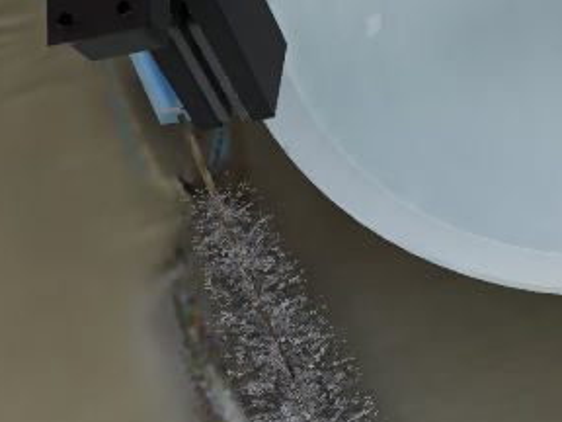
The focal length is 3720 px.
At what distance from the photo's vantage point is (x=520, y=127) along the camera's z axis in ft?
3.600

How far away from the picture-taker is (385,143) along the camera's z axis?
3.563 feet

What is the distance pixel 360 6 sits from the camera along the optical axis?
3.632ft

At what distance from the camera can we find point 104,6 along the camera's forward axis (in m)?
0.908

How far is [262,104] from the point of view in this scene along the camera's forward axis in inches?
38.43

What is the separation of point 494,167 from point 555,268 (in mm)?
80

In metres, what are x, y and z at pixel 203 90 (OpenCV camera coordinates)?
(-0.020, -0.032, 0.976)

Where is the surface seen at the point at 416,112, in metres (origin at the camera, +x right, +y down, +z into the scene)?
(0.040, -0.029, 1.097)

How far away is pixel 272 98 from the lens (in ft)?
3.215

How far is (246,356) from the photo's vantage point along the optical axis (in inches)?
41.10

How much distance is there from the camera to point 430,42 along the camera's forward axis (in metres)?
1.110

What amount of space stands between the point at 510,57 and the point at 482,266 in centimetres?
11.3

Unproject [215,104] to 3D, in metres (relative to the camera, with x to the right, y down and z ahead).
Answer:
(-0.017, -0.028, 0.980)

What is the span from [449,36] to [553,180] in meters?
0.057

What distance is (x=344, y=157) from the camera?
1.033 meters

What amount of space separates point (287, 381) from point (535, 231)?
89mm
